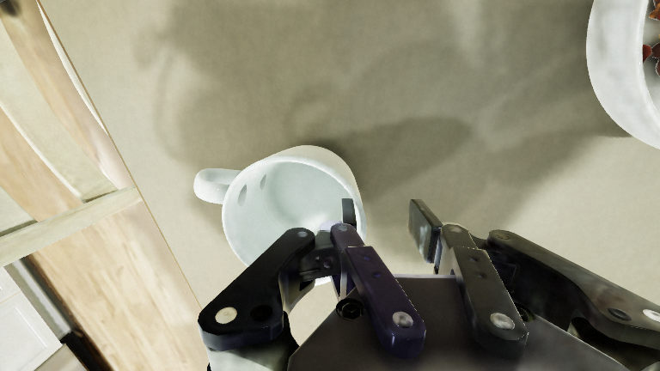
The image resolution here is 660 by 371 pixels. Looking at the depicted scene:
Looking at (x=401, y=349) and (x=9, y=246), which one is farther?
(x=9, y=246)

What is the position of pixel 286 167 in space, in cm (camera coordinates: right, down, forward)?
(-3.5, -1.4, 21.8)

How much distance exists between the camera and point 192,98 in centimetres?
21.7

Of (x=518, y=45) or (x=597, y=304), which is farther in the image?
(x=518, y=45)

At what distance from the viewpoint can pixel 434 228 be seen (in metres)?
0.131

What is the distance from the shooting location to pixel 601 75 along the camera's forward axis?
14.0 cm

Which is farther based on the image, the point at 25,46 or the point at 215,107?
the point at 25,46

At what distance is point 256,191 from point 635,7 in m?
0.225

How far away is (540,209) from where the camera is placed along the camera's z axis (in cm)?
21.9

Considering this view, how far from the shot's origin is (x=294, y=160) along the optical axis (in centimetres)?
14.9

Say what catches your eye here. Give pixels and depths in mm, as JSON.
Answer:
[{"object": "wooden chair", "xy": [31, 116], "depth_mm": 351}]

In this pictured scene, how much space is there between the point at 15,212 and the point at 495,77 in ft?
1.656

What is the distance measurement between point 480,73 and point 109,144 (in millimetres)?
1576

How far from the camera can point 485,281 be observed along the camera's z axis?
83 millimetres

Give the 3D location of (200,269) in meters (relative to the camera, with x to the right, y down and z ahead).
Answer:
(-0.135, 0.088, 0.278)

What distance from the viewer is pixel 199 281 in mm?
284

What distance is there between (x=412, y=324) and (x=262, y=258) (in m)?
0.057

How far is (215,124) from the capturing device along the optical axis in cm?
22.3
